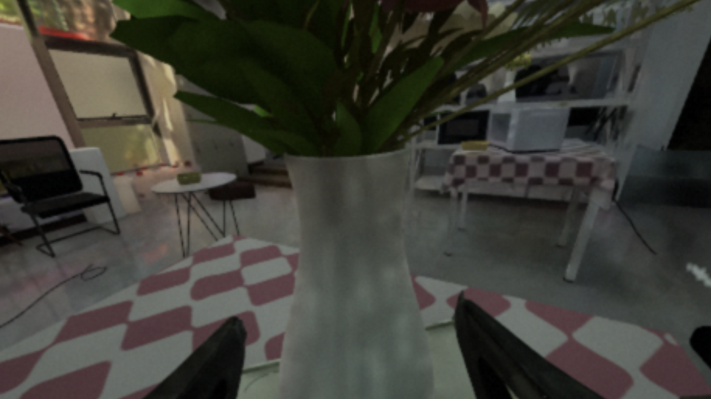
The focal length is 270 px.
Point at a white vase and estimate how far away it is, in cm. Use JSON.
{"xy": [382, 359], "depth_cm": 12.8}
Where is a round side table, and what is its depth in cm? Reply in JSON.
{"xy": [222, 179], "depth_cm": 183.7}
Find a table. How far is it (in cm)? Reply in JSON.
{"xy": [590, 166], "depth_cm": 143.2}
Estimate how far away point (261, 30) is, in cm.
6.3
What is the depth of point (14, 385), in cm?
32.6
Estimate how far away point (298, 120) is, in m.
0.10
